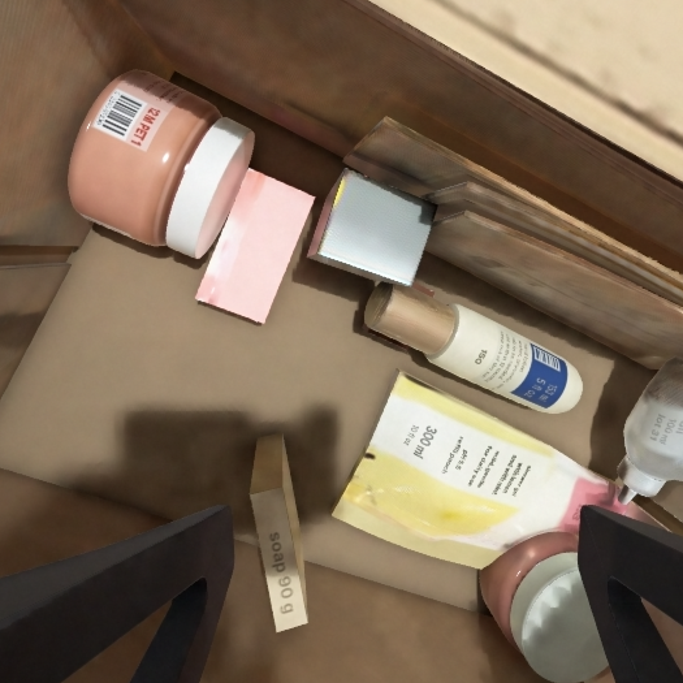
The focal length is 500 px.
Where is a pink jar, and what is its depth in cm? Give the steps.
Pixel: (109, 148)
Opposite edges: (105, 226), (169, 82)
Apparent size = √((169 - 105)² + (226 - 82)²) = 158 px
Real size ≈ 8.6 cm
Depth = focal length · real size / apparent size = 500 · 8.6 / 158 = 27.2 cm
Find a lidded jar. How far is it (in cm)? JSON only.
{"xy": [502, 570], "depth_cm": 37.5}
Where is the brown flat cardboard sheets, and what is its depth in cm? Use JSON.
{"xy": [540, 266], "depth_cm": 27.3}
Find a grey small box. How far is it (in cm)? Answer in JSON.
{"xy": [400, 221], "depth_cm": 26.2}
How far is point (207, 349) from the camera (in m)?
0.352
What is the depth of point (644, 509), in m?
0.405
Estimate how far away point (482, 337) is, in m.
0.336
